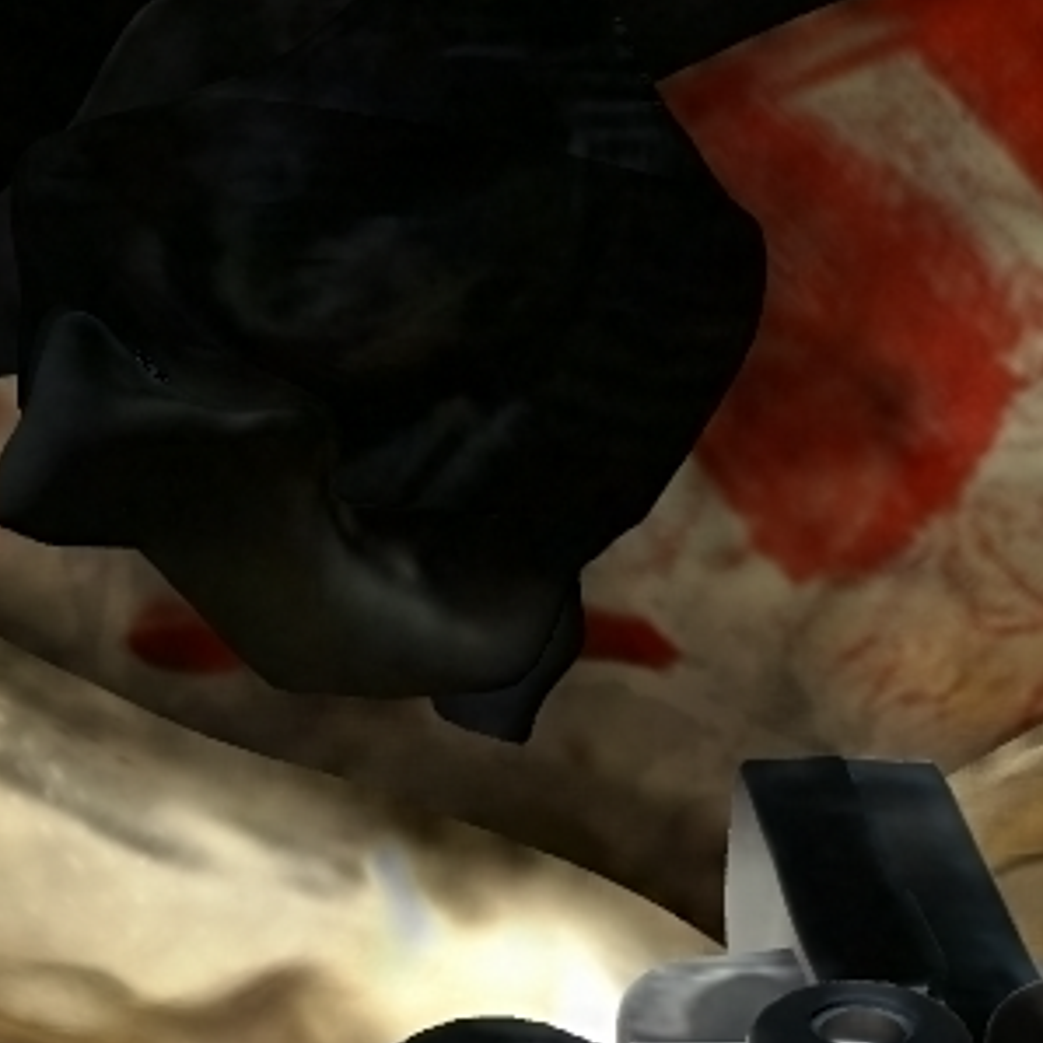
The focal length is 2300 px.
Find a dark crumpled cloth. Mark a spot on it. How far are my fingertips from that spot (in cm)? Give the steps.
Where the fingertips would meet: pixel (822, 885), depth: about 16.9 cm
Dark crumpled cloth: pixel (519, 243), depth: about 24.6 cm
Forward = object depth - fingertip depth = 24.6 - 16.9 = 7.7 cm
Right of the fingertips: about -2.3 cm
Down from the fingertips: about -5.5 cm
Straight-line distance = sqrt(forward^2 + right^2 + down^2) = sqrt(7.7^2 + (-2.3)^2 + (-5.5)^2) = 9.7 cm
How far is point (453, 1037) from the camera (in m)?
0.12
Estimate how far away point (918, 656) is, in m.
0.28
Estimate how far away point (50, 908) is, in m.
0.25
